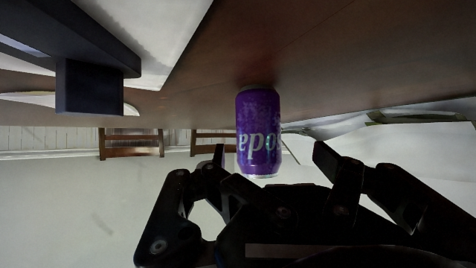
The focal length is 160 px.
you're the gripper. is the purple can near 266,123 less than 0.1 m from your fingertips? Return a boolean.
Answer: True
Operator question: is the spot at pixel 273,151 on the right of the gripper? Return a boolean.
Answer: True
Range to the spot at pixel 279,155? Use a full sentence.
Answer: From the viewpoint of this photo, the spot at pixel 279,155 is 0.218 m away.
Robot, is the spot at pixel 276,80 under 0.2 m from your finger tips? Return a boolean.
Answer: True
